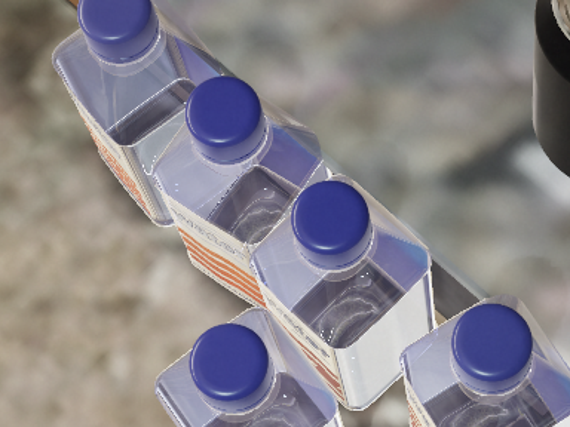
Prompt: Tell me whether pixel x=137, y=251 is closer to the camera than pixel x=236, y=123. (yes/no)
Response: No.

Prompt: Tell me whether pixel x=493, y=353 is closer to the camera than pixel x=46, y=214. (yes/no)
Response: Yes.

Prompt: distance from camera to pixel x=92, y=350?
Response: The depth is 0.938 m.

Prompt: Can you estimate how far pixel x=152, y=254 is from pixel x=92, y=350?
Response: I'd say 0.055 m.

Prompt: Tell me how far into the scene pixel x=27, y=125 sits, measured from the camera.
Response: It's about 0.980 m away.

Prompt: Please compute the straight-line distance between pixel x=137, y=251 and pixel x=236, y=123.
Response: I'd say 0.194 m.

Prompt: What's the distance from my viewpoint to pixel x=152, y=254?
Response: Approximately 0.951 m.

